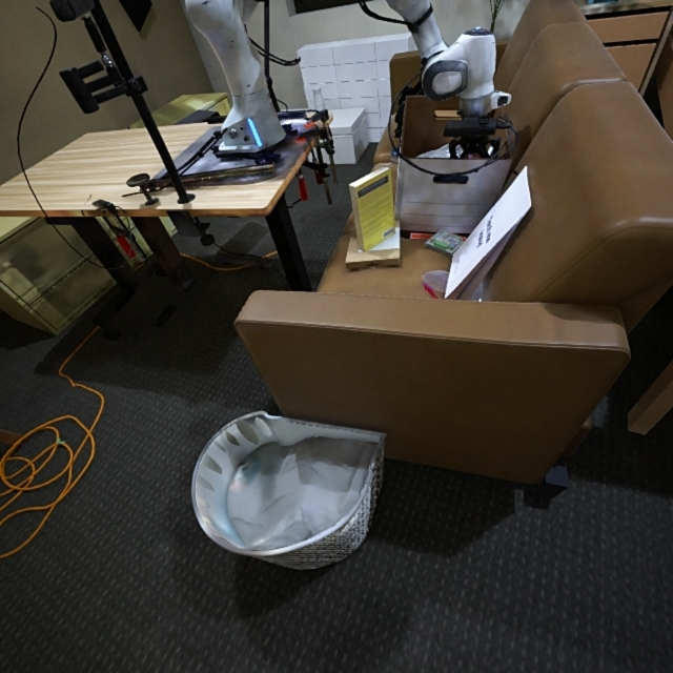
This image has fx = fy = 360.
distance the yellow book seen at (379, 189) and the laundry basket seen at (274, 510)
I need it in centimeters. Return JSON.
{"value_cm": 92.5}

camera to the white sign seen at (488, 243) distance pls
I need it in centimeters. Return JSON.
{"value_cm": 86.3}

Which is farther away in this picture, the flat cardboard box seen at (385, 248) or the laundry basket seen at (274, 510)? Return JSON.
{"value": "flat cardboard box"}

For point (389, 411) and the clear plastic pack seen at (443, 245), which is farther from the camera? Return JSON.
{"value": "clear plastic pack seen at (443, 245)"}

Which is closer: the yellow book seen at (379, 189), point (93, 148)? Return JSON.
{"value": "yellow book seen at (379, 189)"}

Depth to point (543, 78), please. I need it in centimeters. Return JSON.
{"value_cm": 98.9}

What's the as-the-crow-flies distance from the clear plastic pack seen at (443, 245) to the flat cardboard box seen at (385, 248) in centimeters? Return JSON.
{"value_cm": 17.7}

